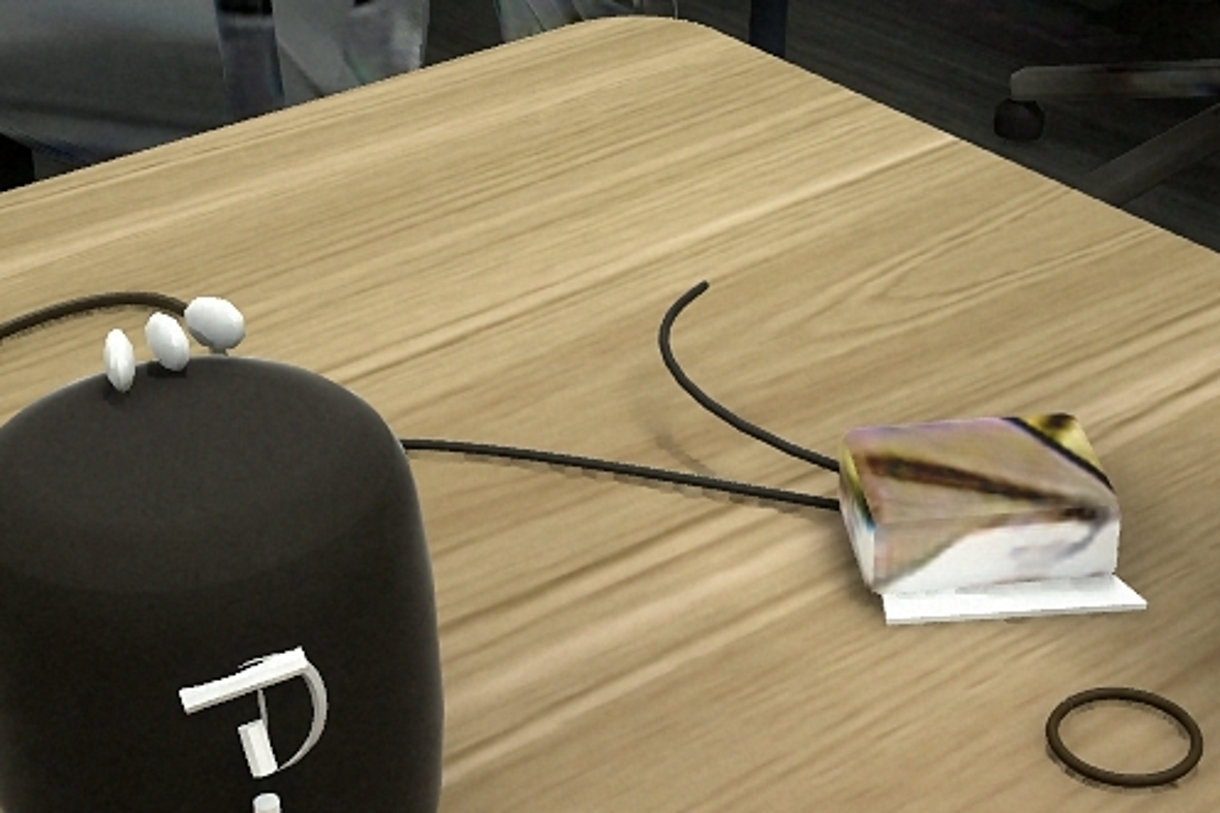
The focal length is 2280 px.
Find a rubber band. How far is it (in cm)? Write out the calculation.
Pixel: (1130, 693)
Endpoints: (1046, 729), (1202, 745)
Apparent size = √((1202 - 1046)² + (745 - 729)²) = 157 px
True size ≈ 3.3 cm
Distance from the camera = focal length × true size / apparent size = 2280 × 3.3 / 157 = 47.9 cm
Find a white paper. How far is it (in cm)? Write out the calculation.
Pixel: (992, 607)
Endpoints: (884, 606), (1133, 590)
Apparent size = √((1133 - 884)² + (606 - 590)²) = 250 px
True size ≈ 6.0 cm
Distance from the camera = focal length × true size / apparent size = 2280 × 6.0 / 250 = 54.7 cm
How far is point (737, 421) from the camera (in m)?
0.589
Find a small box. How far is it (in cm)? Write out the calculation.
Pixel: (938, 539)
Endpoints: (842, 513), (1114, 490)
Apparent size = √((1114 - 842)² + (513 - 490)²) = 273 px
True size ≈ 6.6 cm
Distance from the camera = focal length × true size / apparent size = 2280 × 6.6 / 273 = 55.1 cm
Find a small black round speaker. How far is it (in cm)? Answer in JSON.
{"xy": [295, 740], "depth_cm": 41.4}
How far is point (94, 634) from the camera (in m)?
0.398
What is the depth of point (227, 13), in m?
1.258
